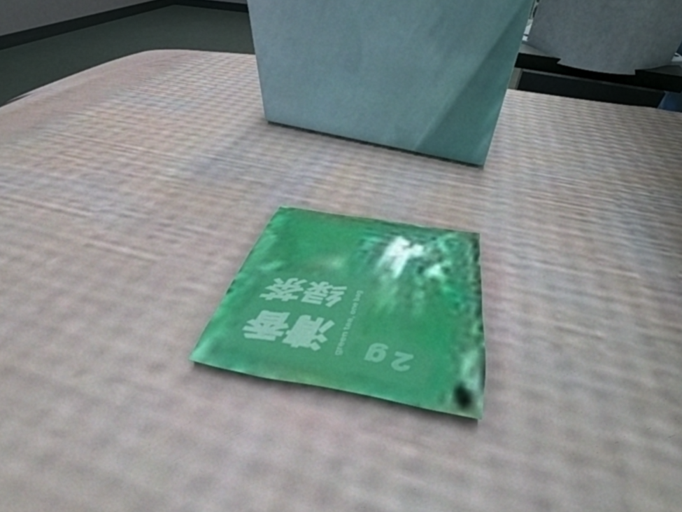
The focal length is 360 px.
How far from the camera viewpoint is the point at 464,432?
0.110 m

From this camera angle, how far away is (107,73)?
13.34 inches

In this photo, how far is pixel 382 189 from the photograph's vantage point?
0.206m

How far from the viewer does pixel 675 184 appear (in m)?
0.210

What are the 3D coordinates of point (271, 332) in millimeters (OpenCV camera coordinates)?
(-24, 27, 131)

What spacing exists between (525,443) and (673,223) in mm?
165

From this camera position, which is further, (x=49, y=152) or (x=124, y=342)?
(x=49, y=152)

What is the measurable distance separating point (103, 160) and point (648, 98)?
48.6 centimetres

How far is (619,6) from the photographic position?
31.6 centimetres

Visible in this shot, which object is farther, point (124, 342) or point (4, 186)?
point (4, 186)

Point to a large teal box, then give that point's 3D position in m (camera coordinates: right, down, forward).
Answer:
(365, 29), at (0.015, -0.127, 0.197)

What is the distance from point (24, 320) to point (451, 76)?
225mm

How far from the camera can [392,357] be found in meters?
0.122

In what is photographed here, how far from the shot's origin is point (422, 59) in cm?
19.5

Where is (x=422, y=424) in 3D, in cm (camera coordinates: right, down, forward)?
(2.6, 5.3, 11.2)

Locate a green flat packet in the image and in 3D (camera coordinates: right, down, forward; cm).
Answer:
[392, 294], at (2.1, 1.5, 13.9)

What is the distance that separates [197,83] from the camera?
325 mm

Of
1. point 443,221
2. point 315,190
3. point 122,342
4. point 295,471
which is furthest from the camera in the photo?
point 315,190

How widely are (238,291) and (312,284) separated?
0.095 ft
